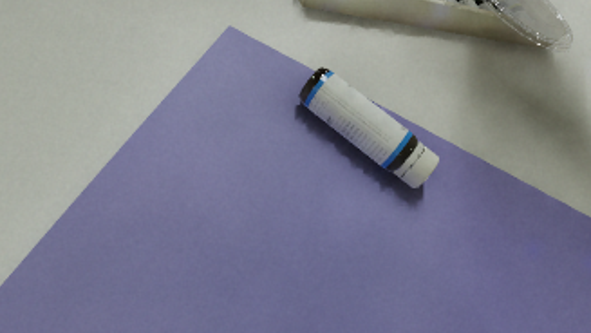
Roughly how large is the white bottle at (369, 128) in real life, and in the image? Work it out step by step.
True size: about 6.6 cm
Opposite edges: (307, 80), (408, 158)
Apparent size = sqrt((408 - 307)^2 + (158 - 80)^2) = 128 px
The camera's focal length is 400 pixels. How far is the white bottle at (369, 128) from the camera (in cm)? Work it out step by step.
Distance = focal length * true size / apparent size = 400 * 6.6 / 128 = 20.6 cm
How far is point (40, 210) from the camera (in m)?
0.14
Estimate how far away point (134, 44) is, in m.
0.21
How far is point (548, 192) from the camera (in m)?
0.27
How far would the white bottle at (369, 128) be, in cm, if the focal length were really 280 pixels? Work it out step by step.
Distance = focal length * true size / apparent size = 280 * 6.6 / 128 = 14.4 cm
